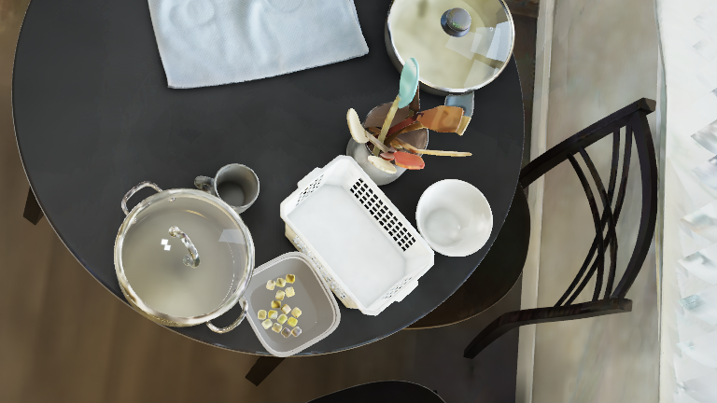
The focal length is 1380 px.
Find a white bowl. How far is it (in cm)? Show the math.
Pixel: (449, 207)
Endpoints: (454, 179), (454, 256)
Apparent size = 256 − 179 = 77 px
True size ≈ 15.6 cm
Distance = focal length × true size ÷ apparent size = 1380 × 15.6 ÷ 77 = 279.6 cm
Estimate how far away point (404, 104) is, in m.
2.678
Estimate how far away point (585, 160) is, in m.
3.068
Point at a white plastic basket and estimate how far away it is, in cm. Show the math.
Pixel: (373, 253)
Endpoints: (303, 178), (405, 296)
Apparent size = √((405 − 303)² + (296 − 178)²) = 156 px
True size ≈ 30.1 cm
Distance = focal length × true size ÷ apparent size = 1380 × 30.1 ÷ 156 = 266.3 cm
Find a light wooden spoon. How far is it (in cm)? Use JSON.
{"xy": [357, 132], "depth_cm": 261.9}
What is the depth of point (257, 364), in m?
3.251
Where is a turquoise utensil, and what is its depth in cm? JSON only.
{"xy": [410, 68], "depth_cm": 264.1}
